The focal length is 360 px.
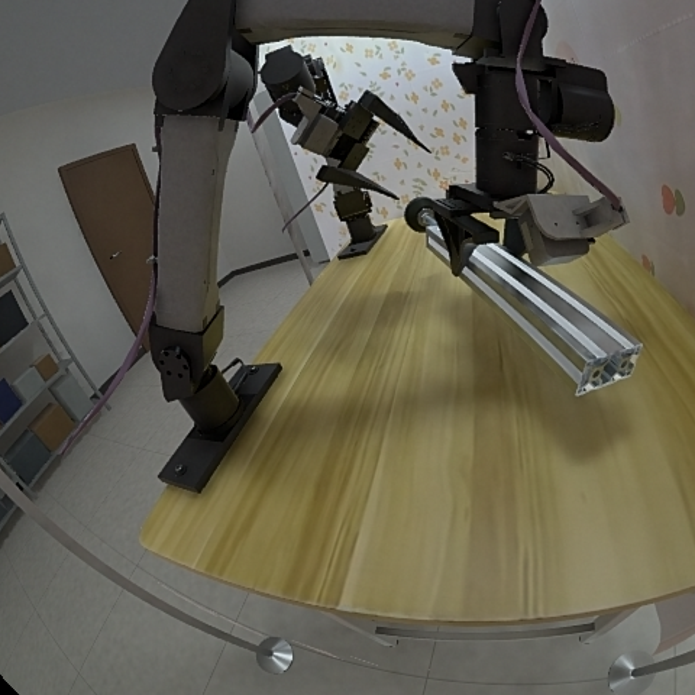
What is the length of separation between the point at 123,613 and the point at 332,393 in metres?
1.414

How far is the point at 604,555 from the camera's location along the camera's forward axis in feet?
0.501

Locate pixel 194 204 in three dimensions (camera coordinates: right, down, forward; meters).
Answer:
(-0.131, -0.117, 0.265)

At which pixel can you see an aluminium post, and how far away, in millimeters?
(513, 294), 261 millimeters

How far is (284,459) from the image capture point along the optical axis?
33.9 cm

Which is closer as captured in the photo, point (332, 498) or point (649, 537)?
point (649, 537)

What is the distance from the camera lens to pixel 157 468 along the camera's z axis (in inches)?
64.61

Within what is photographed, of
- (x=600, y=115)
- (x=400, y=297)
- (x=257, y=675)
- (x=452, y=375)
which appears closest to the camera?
(x=600, y=115)

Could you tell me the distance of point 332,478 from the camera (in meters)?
0.299

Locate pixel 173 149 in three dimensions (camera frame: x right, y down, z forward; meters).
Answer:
(-0.147, -0.157, 0.236)

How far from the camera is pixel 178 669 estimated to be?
28.09 inches

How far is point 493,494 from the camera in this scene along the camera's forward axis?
22.8cm

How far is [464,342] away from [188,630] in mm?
1245

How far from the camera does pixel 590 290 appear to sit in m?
0.382

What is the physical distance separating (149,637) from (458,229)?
58.70 inches

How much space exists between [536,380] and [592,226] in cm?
16.3

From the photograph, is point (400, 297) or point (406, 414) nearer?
point (406, 414)

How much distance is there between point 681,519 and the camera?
0.453ft
